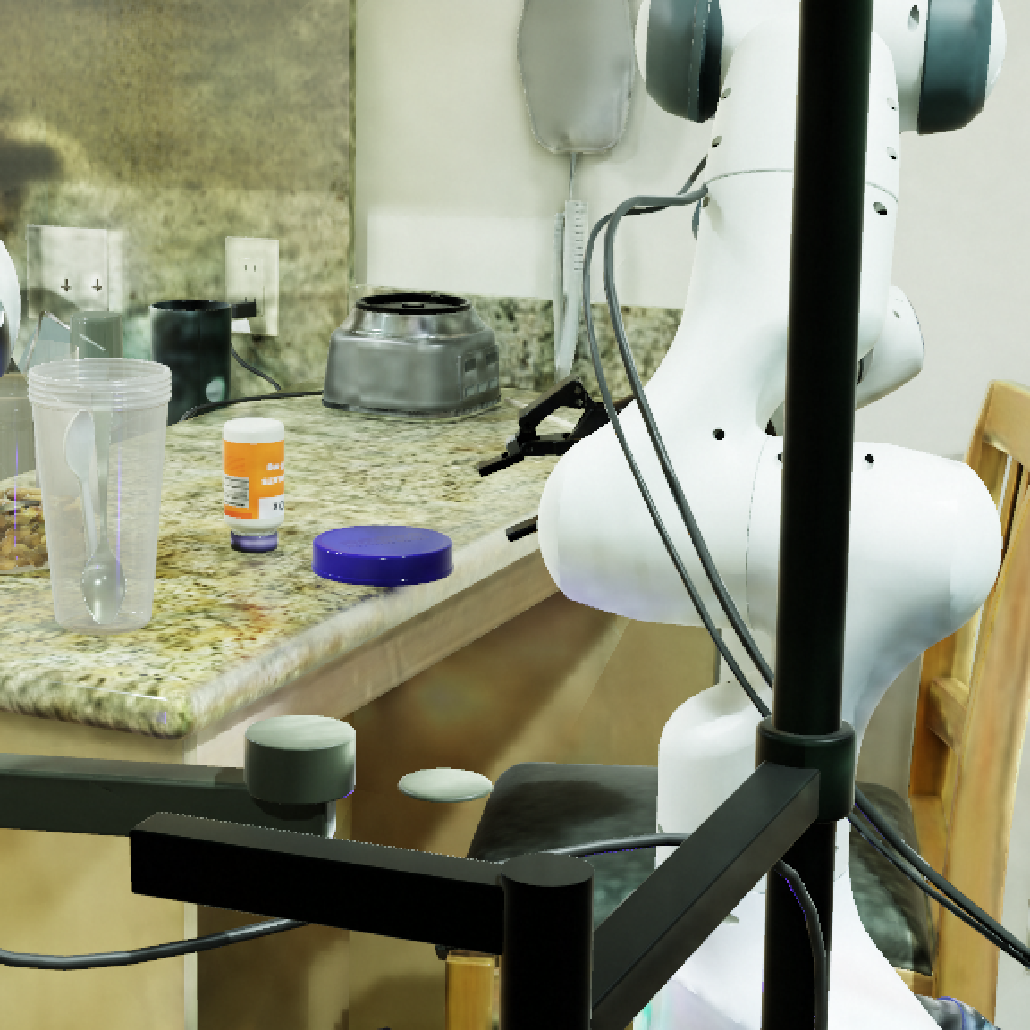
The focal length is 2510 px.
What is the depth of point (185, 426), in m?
2.591
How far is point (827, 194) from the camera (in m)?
0.896
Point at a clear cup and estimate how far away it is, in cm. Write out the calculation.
Location: (101, 512)
Endpoints: (100, 357), (100, 634)
Apparent span = 634 - 357 = 277 px
Real span ≈ 20.6 cm
Distance from the camera = focal length · real span / apparent span = 2510 · 20.6 / 277 = 186.7 cm
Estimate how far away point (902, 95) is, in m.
1.482
